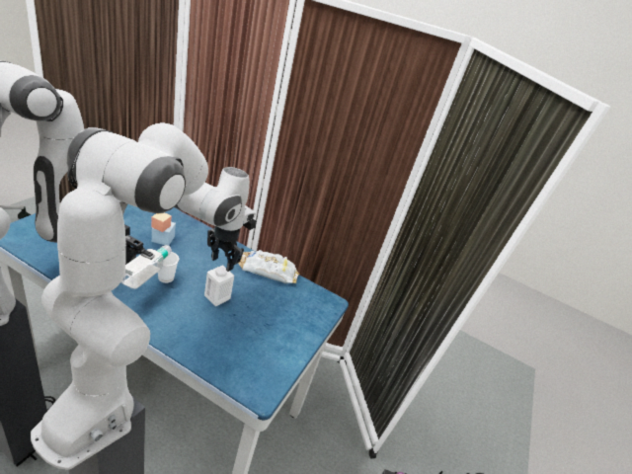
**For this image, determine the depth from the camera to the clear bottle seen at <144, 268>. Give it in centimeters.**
127 cm

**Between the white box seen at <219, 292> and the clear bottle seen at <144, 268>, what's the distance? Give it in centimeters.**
25 cm

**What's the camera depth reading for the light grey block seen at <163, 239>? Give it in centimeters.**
161 cm

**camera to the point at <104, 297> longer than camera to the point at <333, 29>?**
no

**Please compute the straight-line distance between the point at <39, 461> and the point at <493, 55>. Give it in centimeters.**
212 cm

